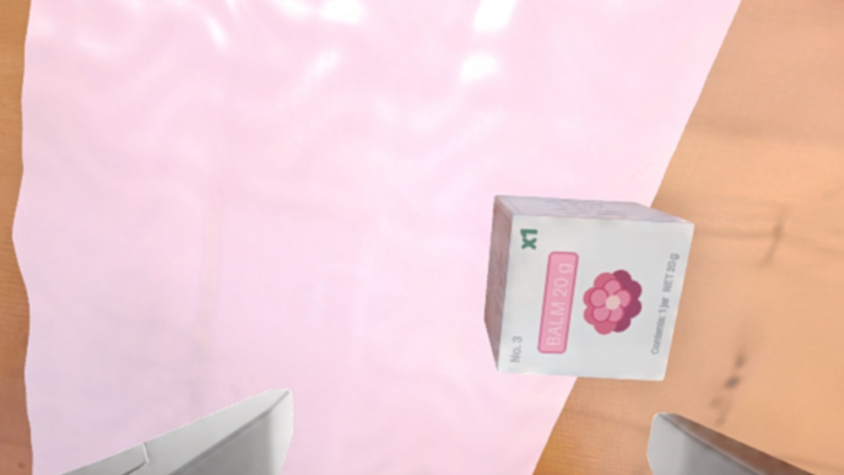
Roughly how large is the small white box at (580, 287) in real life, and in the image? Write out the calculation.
Real size ≈ 5.4 cm
Edge pixels: (487, 282), (680, 293)
Size in pixels = √((680 - 487)² + (293 - 282)²) = 193 px
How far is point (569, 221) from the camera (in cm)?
13.0
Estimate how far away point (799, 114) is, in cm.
16.3
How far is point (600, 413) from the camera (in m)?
0.196
